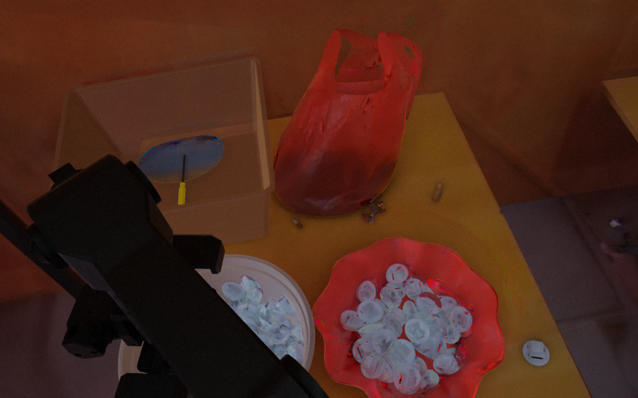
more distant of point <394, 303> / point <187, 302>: point <394, 303>
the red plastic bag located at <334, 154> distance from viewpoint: 72 cm
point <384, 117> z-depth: 68 cm
